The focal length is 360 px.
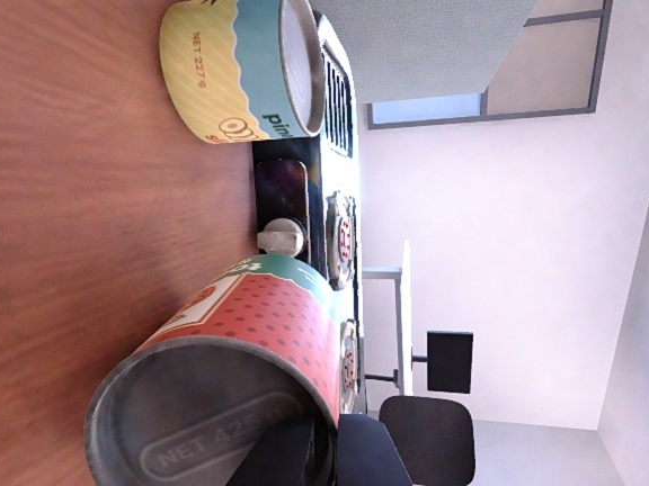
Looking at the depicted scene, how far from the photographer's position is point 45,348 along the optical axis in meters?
0.111

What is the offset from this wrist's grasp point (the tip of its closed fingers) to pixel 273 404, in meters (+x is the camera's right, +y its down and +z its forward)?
(-0.014, -0.009, 0.003)

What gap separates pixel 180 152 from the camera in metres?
0.172

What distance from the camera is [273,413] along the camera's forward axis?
9.9 cm

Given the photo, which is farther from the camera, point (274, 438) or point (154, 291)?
point (154, 291)

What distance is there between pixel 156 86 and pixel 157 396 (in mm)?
125

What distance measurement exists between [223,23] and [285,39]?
2.9cm

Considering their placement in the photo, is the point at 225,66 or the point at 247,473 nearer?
the point at 247,473

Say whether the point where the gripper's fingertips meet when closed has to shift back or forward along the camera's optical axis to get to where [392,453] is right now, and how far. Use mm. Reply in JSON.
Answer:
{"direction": "back", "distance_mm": 19}

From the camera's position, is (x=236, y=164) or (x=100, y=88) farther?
(x=236, y=164)

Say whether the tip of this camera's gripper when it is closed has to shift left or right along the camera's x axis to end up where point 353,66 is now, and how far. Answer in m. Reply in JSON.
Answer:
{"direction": "right", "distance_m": 0.032}

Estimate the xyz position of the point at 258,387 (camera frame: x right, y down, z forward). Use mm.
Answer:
(-18, 39, 98)

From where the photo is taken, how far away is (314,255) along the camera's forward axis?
238 millimetres

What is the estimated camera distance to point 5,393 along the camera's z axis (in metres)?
0.101

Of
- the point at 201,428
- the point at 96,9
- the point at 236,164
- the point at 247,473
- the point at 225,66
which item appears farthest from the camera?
the point at 236,164

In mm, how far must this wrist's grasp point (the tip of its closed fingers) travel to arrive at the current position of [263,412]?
19

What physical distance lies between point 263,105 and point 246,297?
8.8cm

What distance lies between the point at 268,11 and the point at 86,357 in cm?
14.4

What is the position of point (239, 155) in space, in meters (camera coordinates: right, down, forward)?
(-0.052, -0.054, 0.225)

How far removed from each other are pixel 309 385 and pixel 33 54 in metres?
0.122

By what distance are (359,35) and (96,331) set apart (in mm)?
313

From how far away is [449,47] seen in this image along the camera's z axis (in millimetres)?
352

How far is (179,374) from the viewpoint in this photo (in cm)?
9.8

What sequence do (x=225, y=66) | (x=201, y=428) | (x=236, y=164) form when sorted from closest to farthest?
(x=201, y=428) → (x=225, y=66) → (x=236, y=164)

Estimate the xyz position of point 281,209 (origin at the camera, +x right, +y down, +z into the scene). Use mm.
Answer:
(-28, -21, 233)

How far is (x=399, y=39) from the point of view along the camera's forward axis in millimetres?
333

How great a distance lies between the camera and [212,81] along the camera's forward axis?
15.5cm
